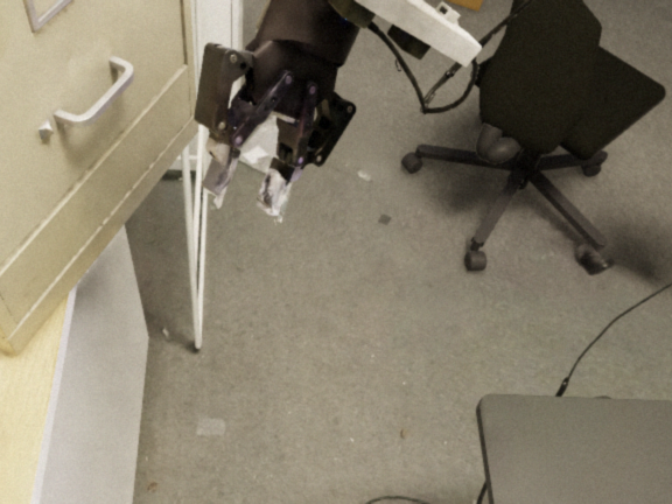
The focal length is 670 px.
sensor-to-spot at pixel (449, 22) distance ... 47.2 cm
3D dist the spot at pixel (632, 81) to the chair at pixel (578, 107) ... 34.2 cm
which nearer the spot at pixel (327, 146) vs the chair at pixel (578, 107) ... the spot at pixel (327, 146)
